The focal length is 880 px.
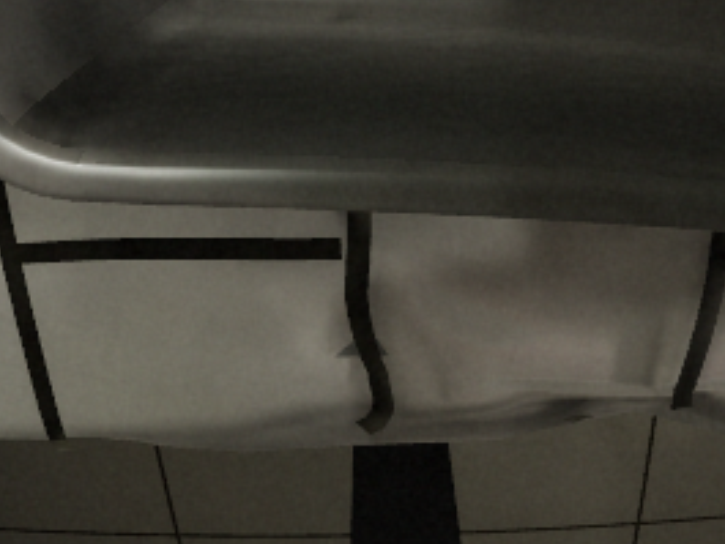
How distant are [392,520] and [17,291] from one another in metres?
0.205

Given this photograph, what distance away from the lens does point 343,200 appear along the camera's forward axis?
11.6 centimetres

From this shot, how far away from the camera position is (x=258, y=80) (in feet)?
0.419

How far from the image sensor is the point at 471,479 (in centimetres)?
114.8

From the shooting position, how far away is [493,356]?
0.169 m

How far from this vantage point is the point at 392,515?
1.100ft

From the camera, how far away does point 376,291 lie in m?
0.168

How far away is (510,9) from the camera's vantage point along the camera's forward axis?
0.472 ft

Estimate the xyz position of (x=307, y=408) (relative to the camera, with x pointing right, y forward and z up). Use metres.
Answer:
(-0.012, 0.188, -0.029)

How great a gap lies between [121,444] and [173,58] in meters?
1.068

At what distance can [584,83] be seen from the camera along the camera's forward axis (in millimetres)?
132

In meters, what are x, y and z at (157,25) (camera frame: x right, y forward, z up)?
(-0.033, 0.136, 0.040)

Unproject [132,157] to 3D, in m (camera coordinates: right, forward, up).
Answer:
(-0.031, 0.114, 0.015)

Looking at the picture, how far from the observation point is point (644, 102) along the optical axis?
0.425 feet

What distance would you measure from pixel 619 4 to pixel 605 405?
99 mm
